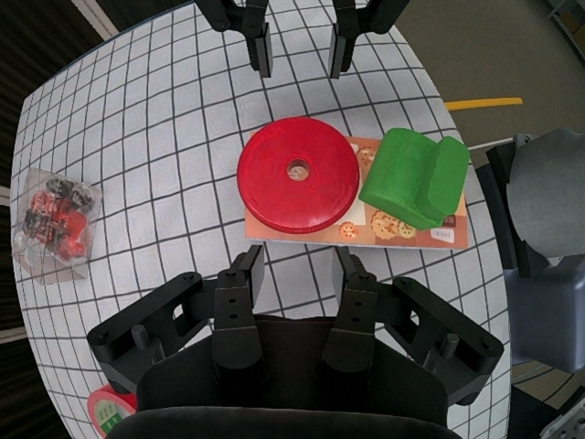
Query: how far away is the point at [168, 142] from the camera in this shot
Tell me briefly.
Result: The camera is 26.9 centimetres from the point at [168, 142].
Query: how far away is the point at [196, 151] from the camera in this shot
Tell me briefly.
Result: The camera is 26.6 centimetres from the point at [196, 151].
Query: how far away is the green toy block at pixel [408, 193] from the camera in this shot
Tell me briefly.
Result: The camera is 17.5 centimetres from the green toy block at pixel [408, 193].
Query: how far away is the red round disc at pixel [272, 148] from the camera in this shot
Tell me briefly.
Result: The camera is 19.9 centimetres from the red round disc at pixel [272, 148].
